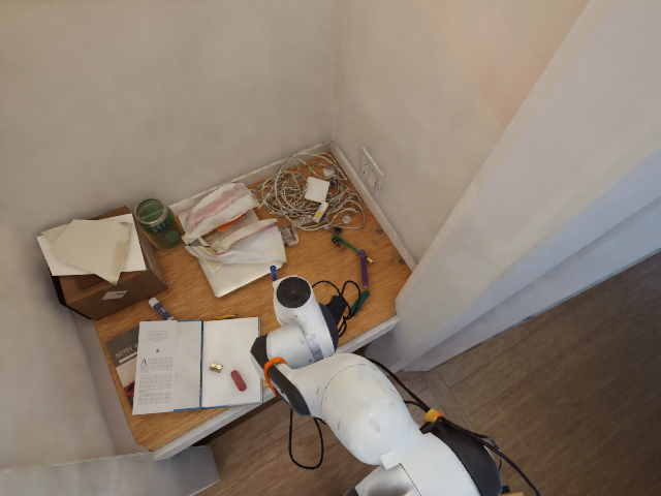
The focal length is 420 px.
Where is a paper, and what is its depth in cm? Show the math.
Position in the image: (94, 250)
Edge pixels: (82, 268), (98, 220)
Span in the image = sqrt((98 - 82)**2 + (268 - 220)**2) = 51 px
Physical span ~ 13.8 cm
Depth = focal length * physical span / span in the image = 420 * 13.8 / 51 = 113.6 cm
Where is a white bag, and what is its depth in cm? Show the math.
Position in the image: (229, 200)
Edge pixels: (232, 183), (234, 264)
Span in the image = sqrt((234 - 232)**2 + (264 - 183)**2) = 81 px
Physical span ~ 25.1 cm
Depth = focal length * physical span / span in the image = 420 * 25.1 / 81 = 130.1 cm
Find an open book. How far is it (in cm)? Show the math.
Position in the image: (169, 376)
Edge pixels: (194, 320), (198, 409)
Span in the image = sqrt((198 - 194)**2 + (409 - 320)**2) = 89 px
Physical span ~ 23.2 cm
Depth = focal length * physical span / span in the image = 420 * 23.2 / 89 = 109.5 cm
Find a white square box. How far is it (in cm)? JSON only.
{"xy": [314, 191], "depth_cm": 134.2}
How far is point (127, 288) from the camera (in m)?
1.11
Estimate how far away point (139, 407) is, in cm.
104.5
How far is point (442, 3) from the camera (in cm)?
70.5
